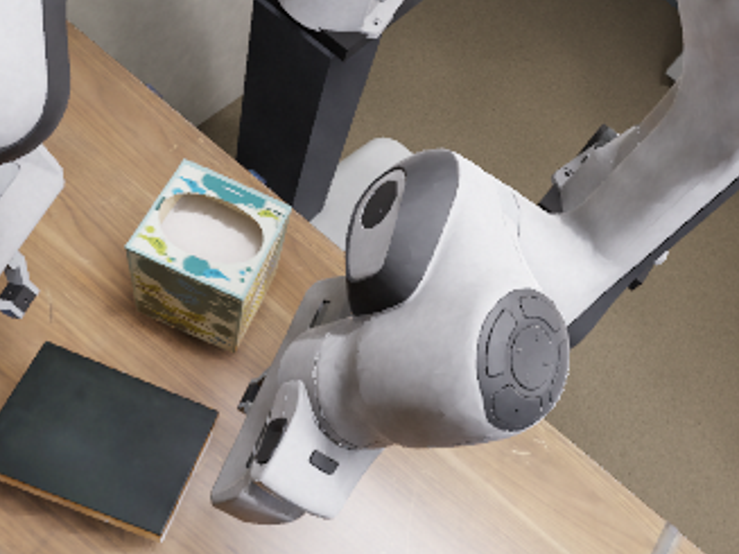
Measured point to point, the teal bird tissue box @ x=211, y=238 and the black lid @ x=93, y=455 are 22.3 centimetres apart.
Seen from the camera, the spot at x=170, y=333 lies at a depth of 64.7 centimetres.
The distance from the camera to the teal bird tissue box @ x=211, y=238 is 60.1 centimetres.
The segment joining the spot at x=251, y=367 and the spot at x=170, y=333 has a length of 9.1 centimetres.
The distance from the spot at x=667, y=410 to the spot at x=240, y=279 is 167.7 centimetres.
